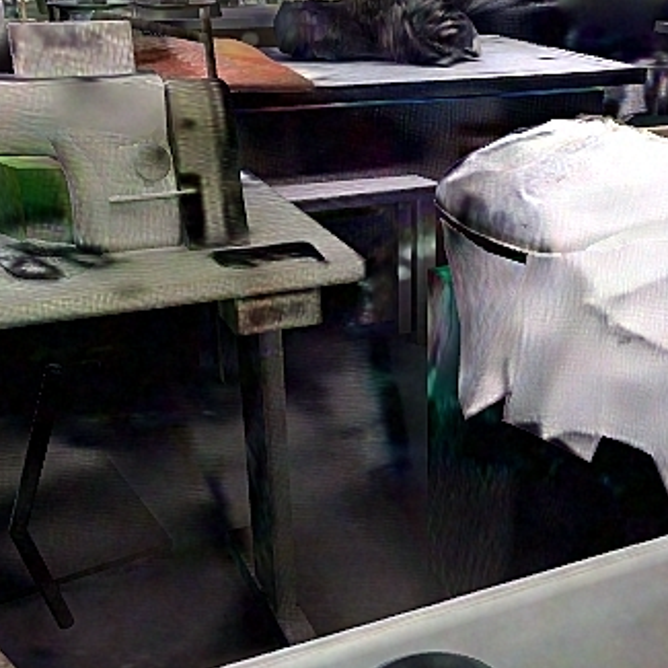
the spot at (416, 638) depth ... 71.7 centimeters
the spot at (605, 642) depth from viewpoint ... 76.1 centimeters
the spot at (391, 636) distance from lens ... 71.4 centimeters
the spot at (381, 652) depth ... 70.9 centimeters
depth at the spot at (656, 566) ... 77.3 centimeters
the spot at (416, 638) / the spot at (605, 642) distance ... 15.0 centimeters
